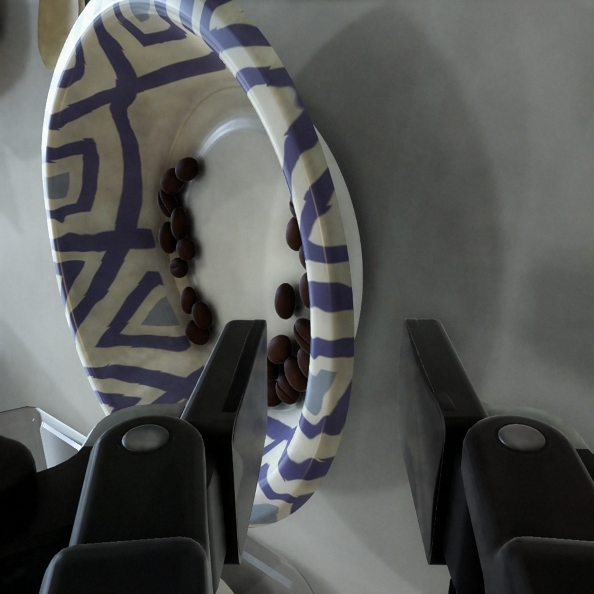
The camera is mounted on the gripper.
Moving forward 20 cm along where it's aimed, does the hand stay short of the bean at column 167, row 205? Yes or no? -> No.
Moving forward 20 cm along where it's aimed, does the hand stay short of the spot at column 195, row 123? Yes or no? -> No.
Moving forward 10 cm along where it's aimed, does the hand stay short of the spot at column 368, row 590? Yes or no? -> No.
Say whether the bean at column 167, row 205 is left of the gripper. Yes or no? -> Yes.
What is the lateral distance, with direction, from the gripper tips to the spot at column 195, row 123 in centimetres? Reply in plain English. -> 3.8 cm to the left, approximately.
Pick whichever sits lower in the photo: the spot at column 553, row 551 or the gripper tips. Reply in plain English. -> The spot at column 553, row 551 is lower in the photo.
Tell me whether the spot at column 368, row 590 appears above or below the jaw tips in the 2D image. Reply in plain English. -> The spot at column 368, row 590 appears below the jaw tips in the 2D image.
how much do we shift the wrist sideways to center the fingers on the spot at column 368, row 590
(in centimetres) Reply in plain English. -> 1.6 cm to the right or so.
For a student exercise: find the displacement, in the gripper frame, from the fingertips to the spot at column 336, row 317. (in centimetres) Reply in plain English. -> 0.3 cm to the right, 0.5 cm up and 1.3 cm forward to get there.
